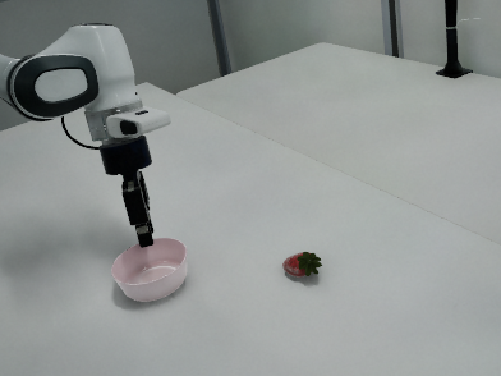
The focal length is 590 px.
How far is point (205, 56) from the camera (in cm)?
259.3
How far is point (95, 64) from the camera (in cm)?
88.0
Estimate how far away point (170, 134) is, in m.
1.506
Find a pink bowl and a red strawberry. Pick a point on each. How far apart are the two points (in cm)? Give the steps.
Pink bowl: at (168, 261), depth ~ 98.3 cm
Red strawberry: at (306, 264), depth ~ 88.4 cm
Difference across the image ~ 23.1 cm
Depth difference = 98.3 - 88.4 = 9.9 cm
Straight-line distance = sqrt(difference across the image**2 + depth difference**2) = sqrt(23.1**2 + 9.9**2) = 25.1 cm
